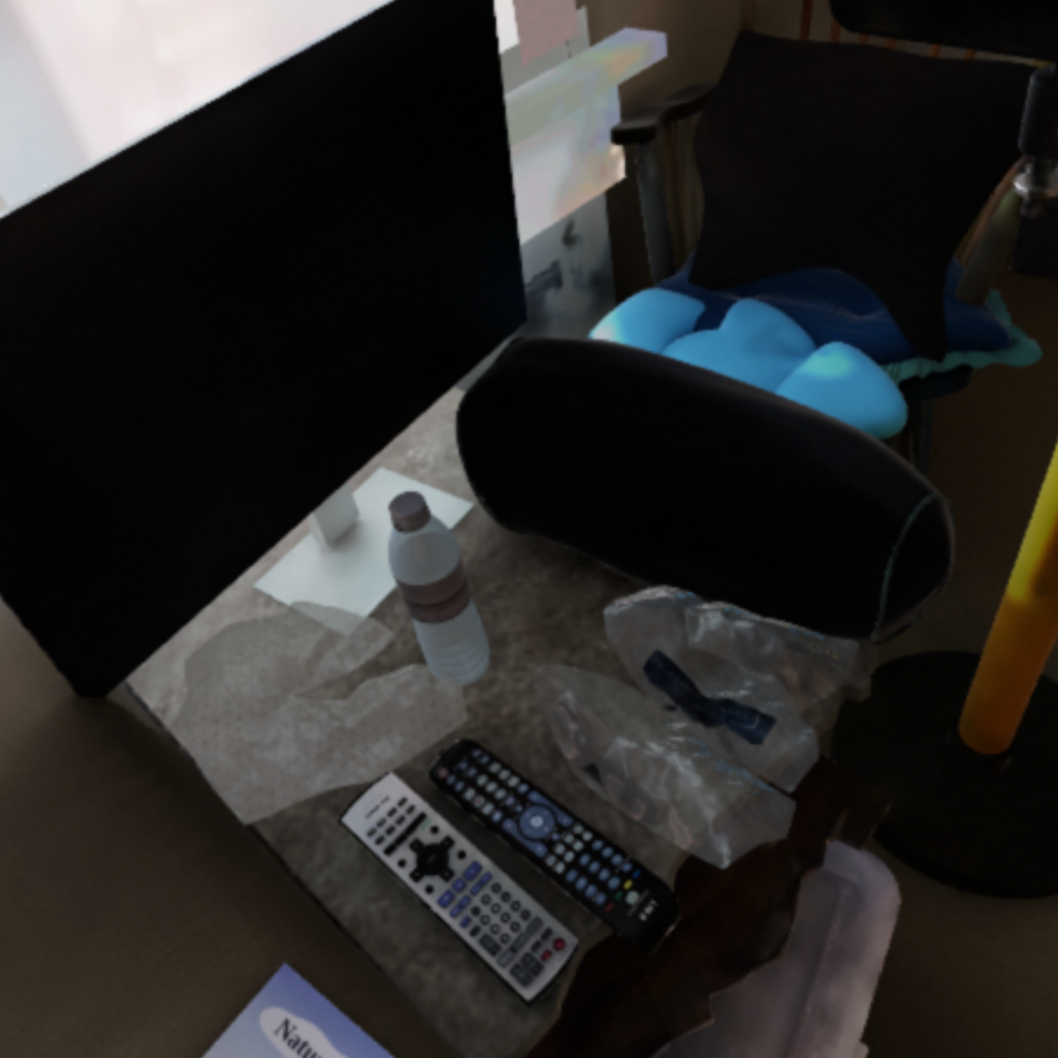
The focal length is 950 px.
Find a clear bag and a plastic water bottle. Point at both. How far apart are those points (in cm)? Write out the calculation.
Clear bag: at (600, 747), depth ≈ 70.4 cm
Plastic water bottle: at (434, 579), depth ≈ 70.2 cm
Gap across the image ≈ 17.6 cm
Depth gap = 70.4 - 70.2 = 0.2 cm
Distance = √(gap across the image² + depth gap²) = √(17.6² + 0.2²) = 17.6 cm
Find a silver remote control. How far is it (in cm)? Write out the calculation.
Position in the image: (506, 932)
Opposite edges: (363, 790), (559, 979)
Span in pixels = √((559 - 363)² + (979 - 790)²) = 272 px
Real span ≈ 19.3 cm
Distance from the camera = focal length · real span / span in pixels = 950 · 19.3 / 272 = 67.4 cm
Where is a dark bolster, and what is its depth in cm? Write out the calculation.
Position in the image: (654, 492)
Opposite edges: (458, 404), (952, 569)
Span in pixels = √((952 - 458)² + (569 - 404)²) = 521 px
Real span ≈ 41.6 cm
Distance from the camera = focal length · real span / span in pixels = 950 · 41.6 / 521 = 75.9 cm
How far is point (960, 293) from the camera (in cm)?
118.7
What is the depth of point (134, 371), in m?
0.64
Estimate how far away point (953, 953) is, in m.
1.11
